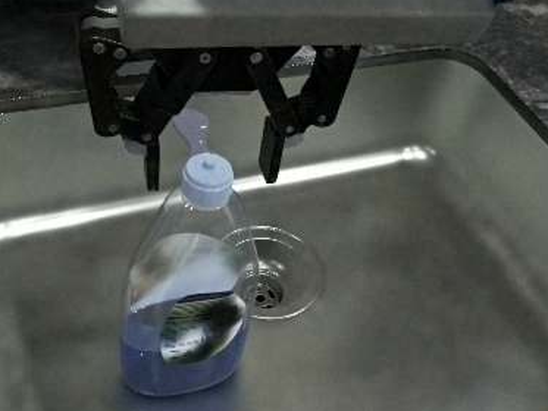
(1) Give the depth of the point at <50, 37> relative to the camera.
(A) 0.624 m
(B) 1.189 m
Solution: A
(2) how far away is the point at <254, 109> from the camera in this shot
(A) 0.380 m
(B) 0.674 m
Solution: B
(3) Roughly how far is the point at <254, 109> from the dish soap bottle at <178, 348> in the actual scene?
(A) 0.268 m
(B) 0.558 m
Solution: A
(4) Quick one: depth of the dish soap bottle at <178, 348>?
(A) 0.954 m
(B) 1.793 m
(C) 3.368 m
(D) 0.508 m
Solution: D
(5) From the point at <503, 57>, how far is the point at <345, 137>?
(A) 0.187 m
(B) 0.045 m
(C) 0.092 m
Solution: A
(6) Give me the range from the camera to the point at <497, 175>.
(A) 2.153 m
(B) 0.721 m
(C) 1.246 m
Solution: B
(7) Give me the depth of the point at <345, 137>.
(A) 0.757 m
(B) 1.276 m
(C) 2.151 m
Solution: A
